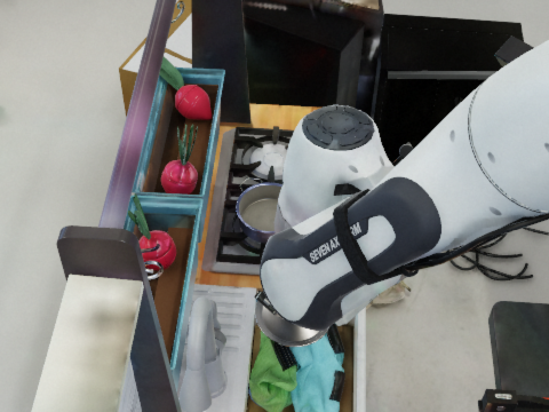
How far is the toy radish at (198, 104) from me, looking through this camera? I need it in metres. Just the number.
1.292

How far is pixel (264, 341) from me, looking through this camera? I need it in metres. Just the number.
1.218

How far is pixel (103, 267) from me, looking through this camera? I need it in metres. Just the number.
0.690

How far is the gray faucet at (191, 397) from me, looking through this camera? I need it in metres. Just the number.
0.978

